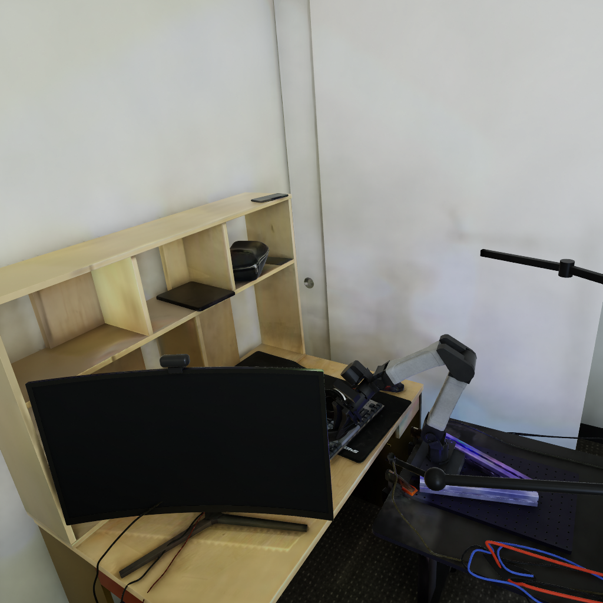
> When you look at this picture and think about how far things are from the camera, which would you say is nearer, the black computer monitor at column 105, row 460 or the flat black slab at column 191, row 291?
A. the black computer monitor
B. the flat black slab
A
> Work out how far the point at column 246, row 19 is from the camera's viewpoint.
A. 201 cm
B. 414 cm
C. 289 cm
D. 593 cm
A
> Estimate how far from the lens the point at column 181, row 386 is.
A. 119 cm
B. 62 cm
A
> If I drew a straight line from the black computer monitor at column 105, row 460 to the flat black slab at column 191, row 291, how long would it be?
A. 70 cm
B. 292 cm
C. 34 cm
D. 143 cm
A
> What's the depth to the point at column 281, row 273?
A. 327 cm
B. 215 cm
B
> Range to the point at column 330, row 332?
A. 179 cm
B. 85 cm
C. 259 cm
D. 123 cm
C
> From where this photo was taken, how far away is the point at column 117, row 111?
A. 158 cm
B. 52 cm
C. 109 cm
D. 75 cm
A
